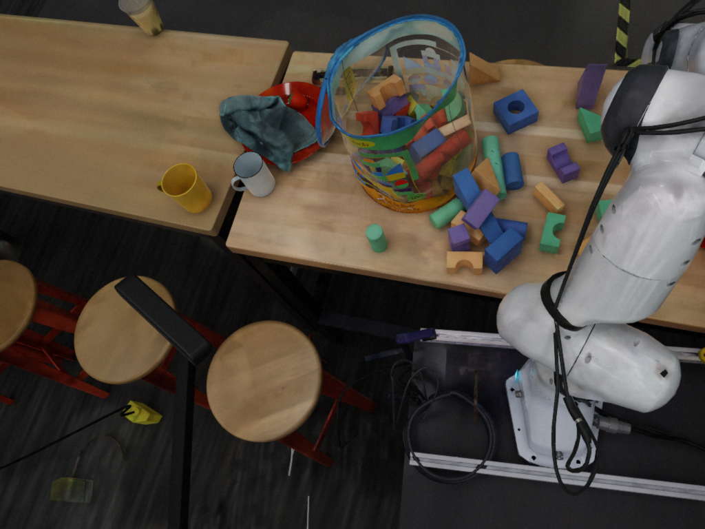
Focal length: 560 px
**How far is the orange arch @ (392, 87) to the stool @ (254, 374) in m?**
0.84 meters.

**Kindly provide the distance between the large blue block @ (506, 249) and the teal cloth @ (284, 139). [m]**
0.60 meters.

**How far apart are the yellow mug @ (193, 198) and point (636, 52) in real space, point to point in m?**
2.18 meters.

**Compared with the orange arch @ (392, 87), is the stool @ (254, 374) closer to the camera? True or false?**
False.

